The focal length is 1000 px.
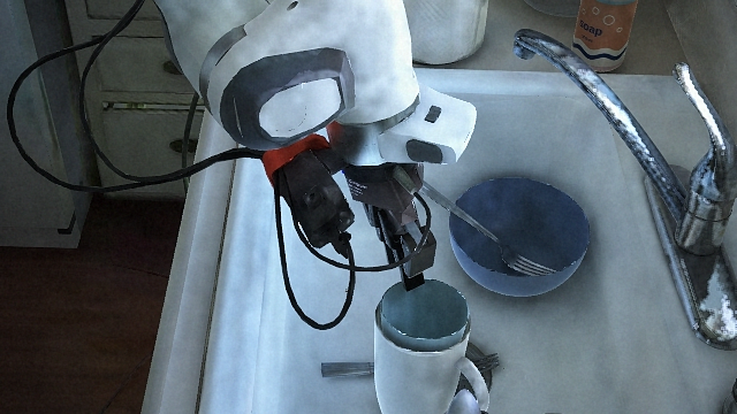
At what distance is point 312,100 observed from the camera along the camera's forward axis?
2.551 feet

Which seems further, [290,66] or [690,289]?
[690,289]

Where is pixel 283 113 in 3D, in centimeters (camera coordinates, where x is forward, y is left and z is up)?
(77.5, 6.6, 7.3)

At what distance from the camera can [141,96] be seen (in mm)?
2100

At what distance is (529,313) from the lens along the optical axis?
1.199 metres

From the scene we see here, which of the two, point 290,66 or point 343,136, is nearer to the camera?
point 290,66

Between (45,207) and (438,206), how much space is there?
3.631ft

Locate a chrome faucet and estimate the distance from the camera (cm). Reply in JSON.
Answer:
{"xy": [671, 192], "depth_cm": 98.4}

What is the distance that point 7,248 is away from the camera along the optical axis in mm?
2267

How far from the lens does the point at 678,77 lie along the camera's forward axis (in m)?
0.919

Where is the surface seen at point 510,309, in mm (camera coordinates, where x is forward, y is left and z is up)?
(1204, -171, -124)

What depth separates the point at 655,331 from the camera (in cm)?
98.3

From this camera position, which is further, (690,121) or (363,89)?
(690,121)

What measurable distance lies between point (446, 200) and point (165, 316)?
1.383ft

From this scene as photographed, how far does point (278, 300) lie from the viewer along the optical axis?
107.1 centimetres

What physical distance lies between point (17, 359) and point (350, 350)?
1128 mm

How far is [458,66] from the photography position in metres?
1.259

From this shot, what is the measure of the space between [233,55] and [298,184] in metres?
0.142

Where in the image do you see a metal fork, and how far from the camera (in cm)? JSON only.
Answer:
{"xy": [365, 367], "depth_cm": 113.2}
